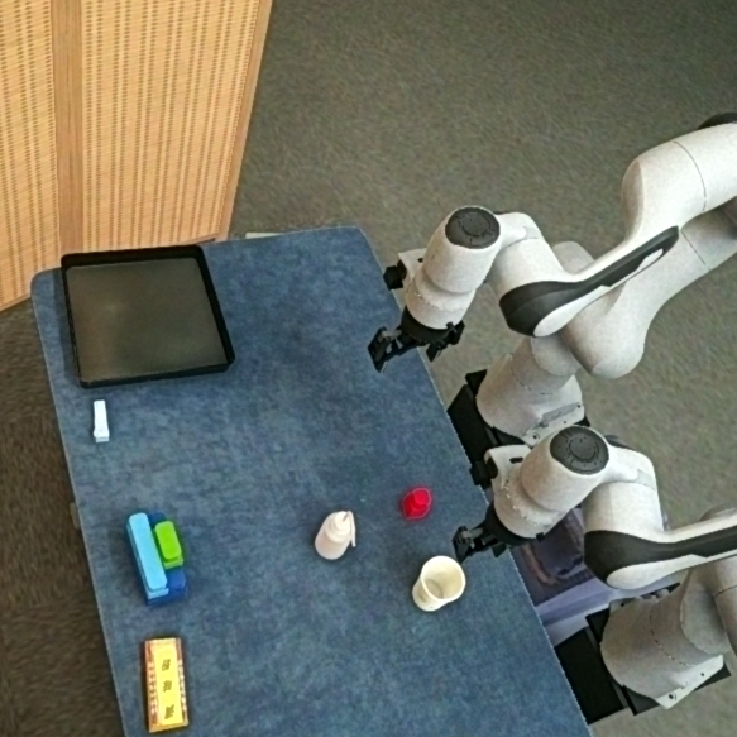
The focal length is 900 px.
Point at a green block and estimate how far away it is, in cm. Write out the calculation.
Pixel: (167, 546)
Edges: (160, 523), (174, 566)
Apparent size = sqrt((174 - 160)**2 + (566 - 523)**2) = 45 px
True size ~ 6.9 cm
Distance from the camera = focal length * true size / apparent size = 900 * 6.9 / 45 = 138.0 cm
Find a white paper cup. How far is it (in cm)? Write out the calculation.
Pixel: (443, 583)
Edges: (413, 595), (461, 569)
Apparent size = sqrt((461 - 413)**2 + (595 - 569)**2) = 55 px
True size ~ 9.6 cm
Distance from the camera = focal length * true size / apparent size = 900 * 9.6 / 55 = 157.1 cm
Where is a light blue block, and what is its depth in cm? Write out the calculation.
Pixel: (151, 556)
Edges: (134, 514), (159, 596)
Apparent size = sqrt((159 - 134)**2 + (596 - 514)**2) = 86 px
True size ~ 13.2 cm
Distance from the camera = focal length * true size / apparent size = 900 * 13.2 / 86 = 138.1 cm
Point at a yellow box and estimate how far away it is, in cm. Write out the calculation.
Pixel: (167, 692)
Edges: (146, 686), (184, 683)
Apparent size = sqrt((184 - 146)**2 + (686 - 683)**2) = 38 px
True size ~ 5.6 cm
Distance from the camera = focal length * true size / apparent size = 900 * 5.6 / 38 = 132.6 cm
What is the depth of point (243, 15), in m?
2.131
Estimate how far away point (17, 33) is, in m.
1.844
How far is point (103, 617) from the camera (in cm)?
141.1
